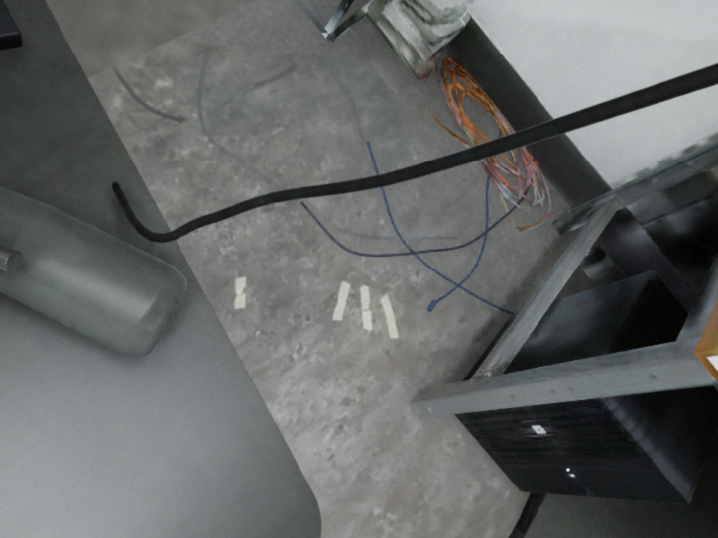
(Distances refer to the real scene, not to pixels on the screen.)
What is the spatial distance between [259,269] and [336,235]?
23.8 centimetres

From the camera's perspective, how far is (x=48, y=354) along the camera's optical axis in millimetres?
276

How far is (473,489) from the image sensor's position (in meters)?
1.377

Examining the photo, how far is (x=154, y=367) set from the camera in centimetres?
29.9

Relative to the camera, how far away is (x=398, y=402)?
1.348 metres

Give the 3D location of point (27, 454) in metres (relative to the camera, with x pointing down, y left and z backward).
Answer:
(0.091, 0.163, -0.259)

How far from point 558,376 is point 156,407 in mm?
832

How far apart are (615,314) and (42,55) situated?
1.158 meters

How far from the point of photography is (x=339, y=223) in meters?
1.425

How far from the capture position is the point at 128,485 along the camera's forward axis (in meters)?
0.276

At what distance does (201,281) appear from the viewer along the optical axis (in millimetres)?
1200

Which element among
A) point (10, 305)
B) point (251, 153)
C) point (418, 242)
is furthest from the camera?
point (418, 242)

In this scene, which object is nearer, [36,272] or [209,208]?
[36,272]

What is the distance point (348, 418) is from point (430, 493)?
27.6 cm

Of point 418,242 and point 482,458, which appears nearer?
point 482,458

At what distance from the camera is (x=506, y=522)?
1.394 m

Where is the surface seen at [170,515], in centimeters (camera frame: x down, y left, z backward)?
(13.0, 10.0, -28.1)
